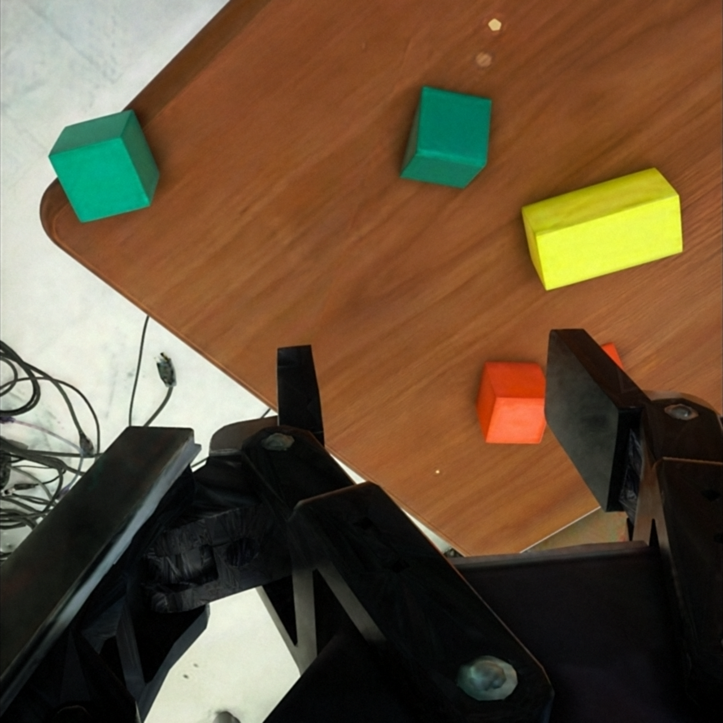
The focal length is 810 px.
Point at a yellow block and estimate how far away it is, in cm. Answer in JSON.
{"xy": [597, 236], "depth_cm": 34.2}
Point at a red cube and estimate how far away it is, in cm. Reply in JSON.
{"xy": [517, 395], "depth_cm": 39.5}
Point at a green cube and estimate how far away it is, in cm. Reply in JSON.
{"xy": [82, 161], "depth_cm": 30.5}
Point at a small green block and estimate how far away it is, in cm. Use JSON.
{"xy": [430, 151], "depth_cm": 32.3}
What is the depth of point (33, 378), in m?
1.285
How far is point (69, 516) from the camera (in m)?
0.100
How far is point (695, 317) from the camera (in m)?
0.408
